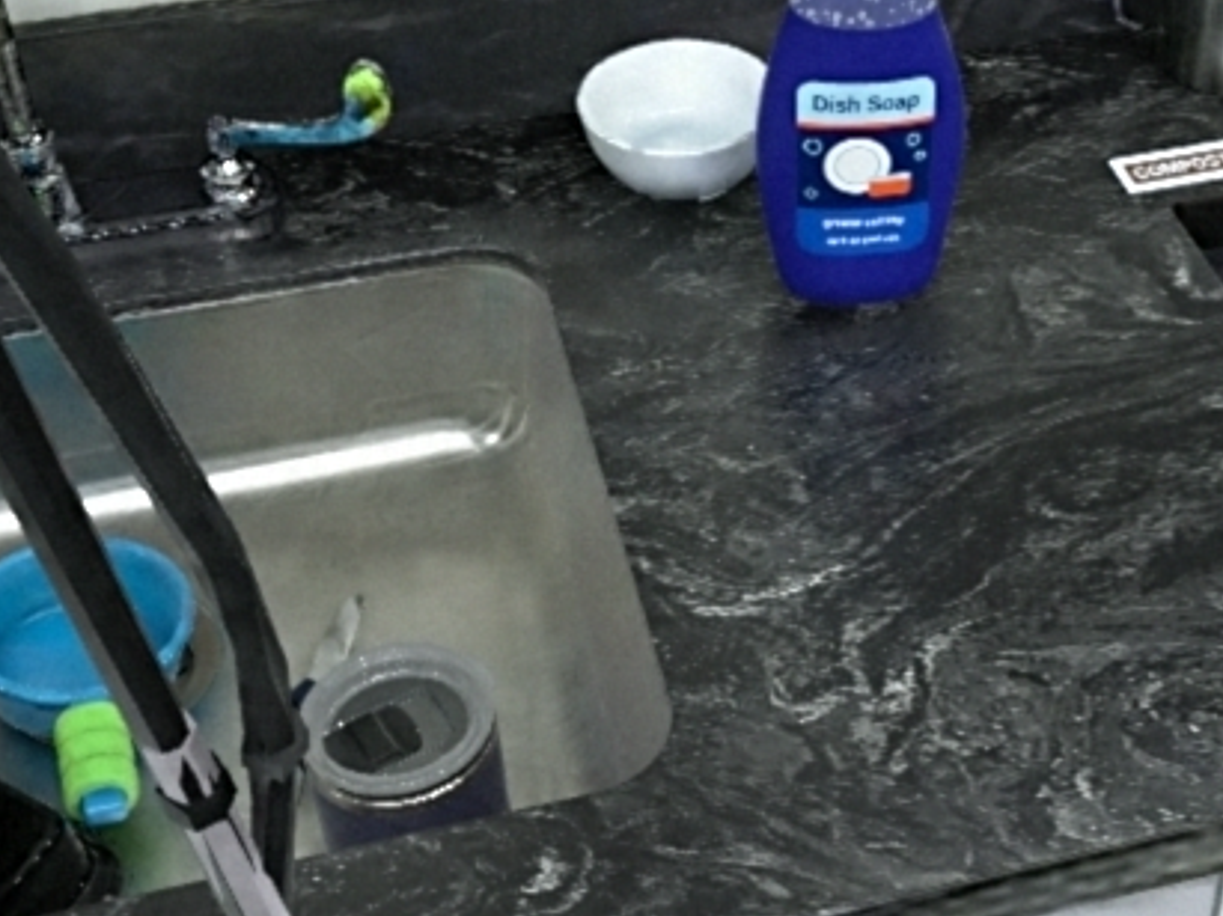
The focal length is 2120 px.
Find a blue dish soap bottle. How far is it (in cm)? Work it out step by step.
Position in the image: (873, 7)
Endpoints: (758, 90), (964, 90)
Span in the image = 964 - 758 = 206 px
Physical span: about 10.6 cm
Distance from the camera = focal length * physical span / span in the image = 2120 * 10.6 / 206 = 109.1 cm
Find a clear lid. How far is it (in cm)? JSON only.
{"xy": [364, 706], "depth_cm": 99.5}
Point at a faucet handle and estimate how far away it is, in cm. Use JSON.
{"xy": [376, 96], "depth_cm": 115.2}
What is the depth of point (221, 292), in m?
1.172
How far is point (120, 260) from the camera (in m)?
1.180
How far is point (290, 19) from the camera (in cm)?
121.2
